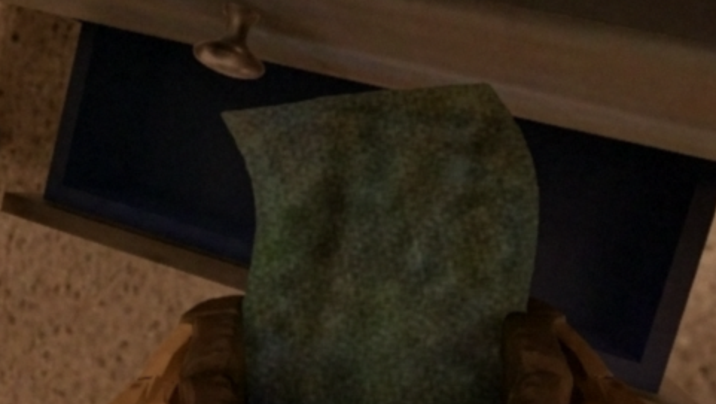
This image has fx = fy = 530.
Depth to point [576, 254], please. (Unit: inches) Just the number.
=> 18.8
Estimate the distance between the camera and point [280, 345]. (Unit: inches) Just the number.
=> 4.9
depth of point [445, 196]
(Unit: inches) Just the number.
=> 5.0
Let me know whether point [255, 278] is farther from the camera than 3.5 inches. Write 1 for yes and 0 for no.
=> 1
